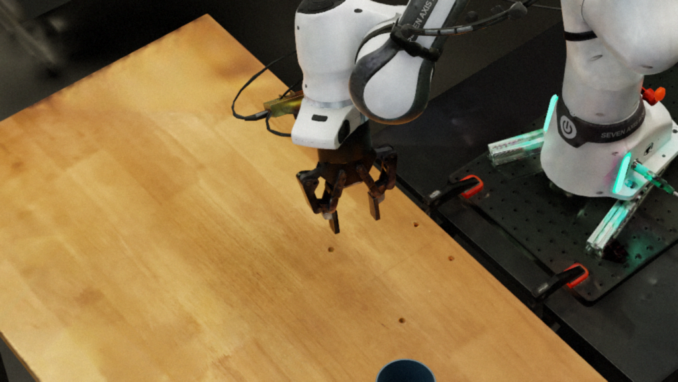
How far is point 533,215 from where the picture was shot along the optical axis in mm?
2285

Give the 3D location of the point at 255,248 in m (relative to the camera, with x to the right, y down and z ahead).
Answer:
(-0.120, 0.082, 2.219)

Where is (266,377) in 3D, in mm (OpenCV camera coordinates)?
(-98, 251, 2074)

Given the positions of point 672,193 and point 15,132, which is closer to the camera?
point 672,193

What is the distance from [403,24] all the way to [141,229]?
0.608 m

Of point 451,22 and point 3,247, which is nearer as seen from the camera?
point 451,22

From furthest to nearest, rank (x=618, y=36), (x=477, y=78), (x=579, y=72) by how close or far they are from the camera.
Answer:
(x=477, y=78), (x=579, y=72), (x=618, y=36)

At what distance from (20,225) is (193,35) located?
46.0cm

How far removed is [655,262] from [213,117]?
0.706 meters

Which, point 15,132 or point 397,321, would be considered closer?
point 397,321

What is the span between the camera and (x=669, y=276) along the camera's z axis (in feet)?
7.305

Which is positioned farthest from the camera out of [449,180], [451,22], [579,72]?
[449,180]

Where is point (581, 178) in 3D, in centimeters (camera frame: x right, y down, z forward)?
(35.2, -1.8, 224.2)

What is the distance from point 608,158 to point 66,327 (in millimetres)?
802

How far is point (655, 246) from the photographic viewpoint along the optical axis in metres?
2.246

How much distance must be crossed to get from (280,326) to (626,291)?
19.75 inches

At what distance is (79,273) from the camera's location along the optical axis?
2.190 metres

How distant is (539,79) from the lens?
248.8 centimetres

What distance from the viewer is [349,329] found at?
2125mm

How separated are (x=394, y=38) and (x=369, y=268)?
18.33 inches

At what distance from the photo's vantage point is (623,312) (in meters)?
2.184

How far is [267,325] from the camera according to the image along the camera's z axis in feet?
6.989

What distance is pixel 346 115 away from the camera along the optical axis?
1.973m
